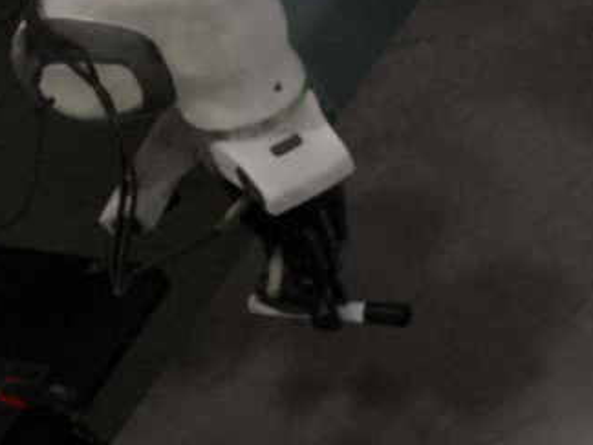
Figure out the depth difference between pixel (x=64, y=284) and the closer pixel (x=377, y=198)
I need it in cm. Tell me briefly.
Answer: Relative to pixel (x=377, y=198), pixel (x=64, y=284) is further back by 24 cm.
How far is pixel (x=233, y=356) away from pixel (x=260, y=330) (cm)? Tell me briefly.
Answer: Between pixel (x=233, y=356) and pixel (x=260, y=330), the distance is 3 cm.
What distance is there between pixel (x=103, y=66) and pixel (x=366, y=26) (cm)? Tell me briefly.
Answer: The distance from pixel (x=103, y=66) to pixel (x=366, y=26) is 112 cm.
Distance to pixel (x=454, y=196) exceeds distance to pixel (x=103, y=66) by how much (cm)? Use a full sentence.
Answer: Along the depth axis, pixel (x=454, y=196) lies beyond pixel (x=103, y=66) by 33 cm.
